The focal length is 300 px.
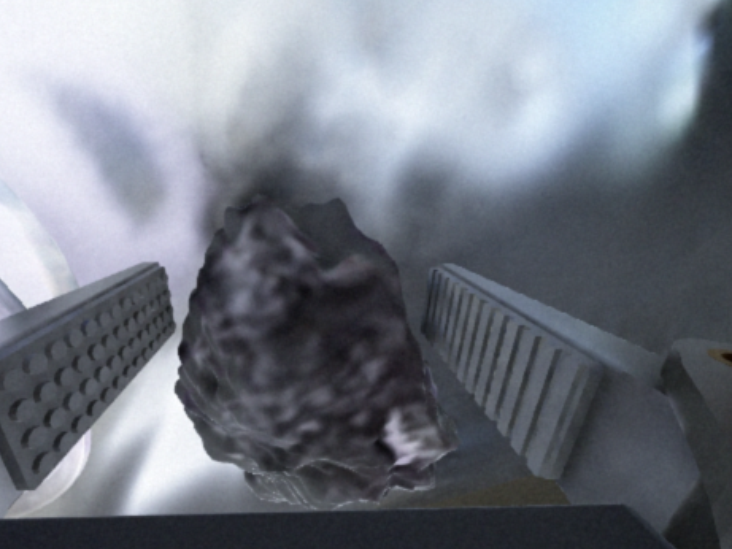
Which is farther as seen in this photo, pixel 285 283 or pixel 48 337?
pixel 285 283

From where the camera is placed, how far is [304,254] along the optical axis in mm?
79

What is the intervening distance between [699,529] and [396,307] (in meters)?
0.054

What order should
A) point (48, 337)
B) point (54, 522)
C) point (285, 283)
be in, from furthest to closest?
point (285, 283), point (48, 337), point (54, 522)

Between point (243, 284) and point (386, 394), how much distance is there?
0.177 feet

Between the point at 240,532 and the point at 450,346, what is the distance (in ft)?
0.232

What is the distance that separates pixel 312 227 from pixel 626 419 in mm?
69

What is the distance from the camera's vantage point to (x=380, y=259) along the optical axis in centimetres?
7.9

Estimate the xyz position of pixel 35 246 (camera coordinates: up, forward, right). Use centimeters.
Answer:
(0.7, 5.9, -8.2)

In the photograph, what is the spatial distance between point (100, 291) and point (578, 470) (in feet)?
0.301

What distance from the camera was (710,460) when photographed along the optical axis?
2.8cm

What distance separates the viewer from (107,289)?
0.055 meters

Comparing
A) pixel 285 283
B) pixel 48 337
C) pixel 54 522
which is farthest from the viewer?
pixel 285 283

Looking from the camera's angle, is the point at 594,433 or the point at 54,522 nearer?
the point at 54,522

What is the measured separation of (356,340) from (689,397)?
5.6 cm

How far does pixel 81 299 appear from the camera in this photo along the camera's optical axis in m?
0.049

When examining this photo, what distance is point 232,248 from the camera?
0.077 m

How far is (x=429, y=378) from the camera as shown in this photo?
0.111 m

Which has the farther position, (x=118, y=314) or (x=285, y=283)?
(x=285, y=283)

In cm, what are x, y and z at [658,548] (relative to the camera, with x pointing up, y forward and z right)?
(-1.8, 2.2, 1.8)

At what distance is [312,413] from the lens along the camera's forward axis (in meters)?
0.089

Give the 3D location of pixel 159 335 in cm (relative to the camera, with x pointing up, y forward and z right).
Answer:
(-1.8, 7.2, -5.9)

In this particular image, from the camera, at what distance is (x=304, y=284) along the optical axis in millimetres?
80
